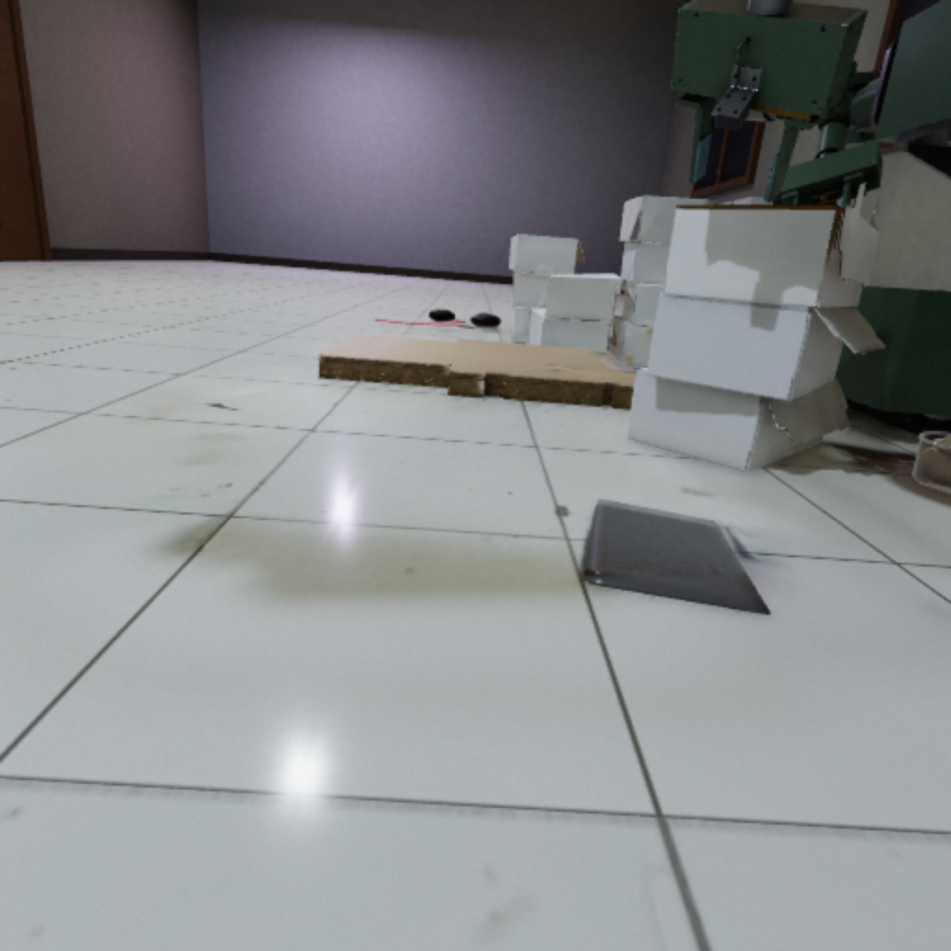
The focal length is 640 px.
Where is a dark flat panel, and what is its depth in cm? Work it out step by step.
Position in the image: (625, 558)
Edge pixels: (589, 540), (742, 567)
Span in pixels = sqrt((742 - 589)^2 + (567 - 540)^2) = 155 px
Actual span ≈ 13.2 cm
Distance = focal length * actual span / span in pixels = 640 * 13.2 / 155 = 54.5 cm
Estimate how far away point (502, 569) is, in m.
0.518
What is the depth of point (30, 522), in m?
0.531
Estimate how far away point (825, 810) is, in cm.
30.4
